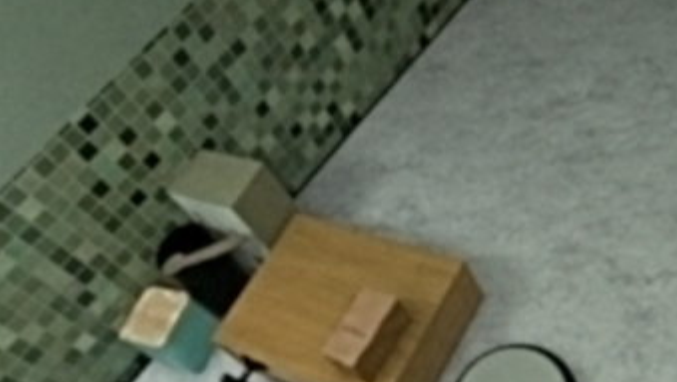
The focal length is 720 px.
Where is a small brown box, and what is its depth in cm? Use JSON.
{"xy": [362, 353], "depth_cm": 112.4}
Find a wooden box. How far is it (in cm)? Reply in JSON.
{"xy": [254, 331], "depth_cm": 131.8}
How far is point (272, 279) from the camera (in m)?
1.372
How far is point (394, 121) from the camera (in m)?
1.691
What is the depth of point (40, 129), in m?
1.198
